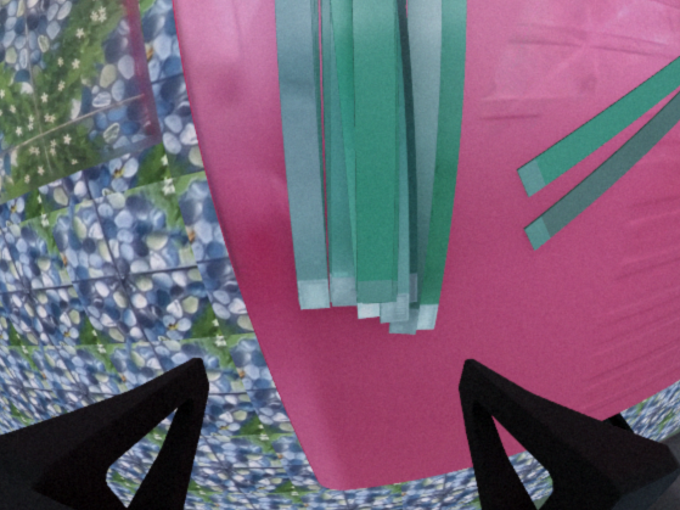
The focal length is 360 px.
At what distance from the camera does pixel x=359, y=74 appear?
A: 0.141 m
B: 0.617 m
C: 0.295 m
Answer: A
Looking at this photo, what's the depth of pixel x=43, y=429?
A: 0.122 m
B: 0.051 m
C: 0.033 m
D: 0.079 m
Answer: B
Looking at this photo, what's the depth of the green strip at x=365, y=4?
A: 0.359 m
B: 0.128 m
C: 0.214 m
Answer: B
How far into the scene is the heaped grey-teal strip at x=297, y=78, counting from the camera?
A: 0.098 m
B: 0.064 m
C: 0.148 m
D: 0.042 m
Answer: C
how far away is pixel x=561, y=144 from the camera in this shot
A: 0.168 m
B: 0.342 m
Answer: A
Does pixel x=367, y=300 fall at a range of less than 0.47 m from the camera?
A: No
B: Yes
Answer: B
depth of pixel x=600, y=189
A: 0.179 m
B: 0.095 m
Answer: A
